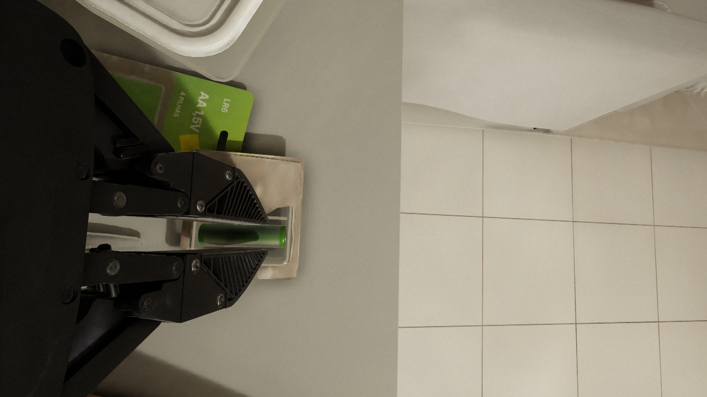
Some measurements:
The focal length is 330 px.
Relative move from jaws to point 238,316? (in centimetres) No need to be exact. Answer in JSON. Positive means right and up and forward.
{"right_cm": -1, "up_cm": -5, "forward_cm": 2}
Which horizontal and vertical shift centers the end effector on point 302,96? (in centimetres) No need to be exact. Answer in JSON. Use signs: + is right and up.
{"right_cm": 2, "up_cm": 10}
